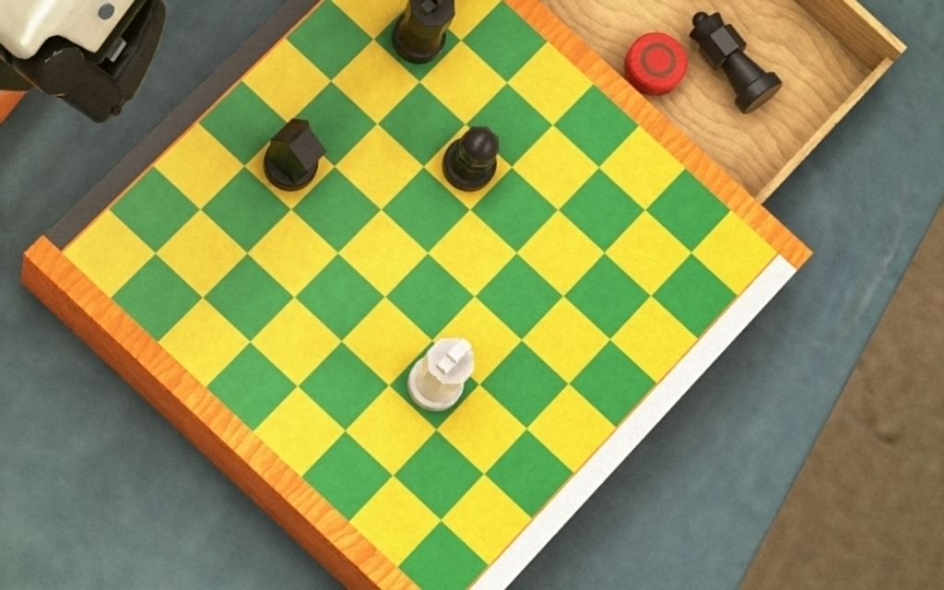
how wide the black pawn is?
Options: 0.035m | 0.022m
0.022m

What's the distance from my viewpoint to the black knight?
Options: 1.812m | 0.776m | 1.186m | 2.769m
1.186m

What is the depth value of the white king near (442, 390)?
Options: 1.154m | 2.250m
1.154m

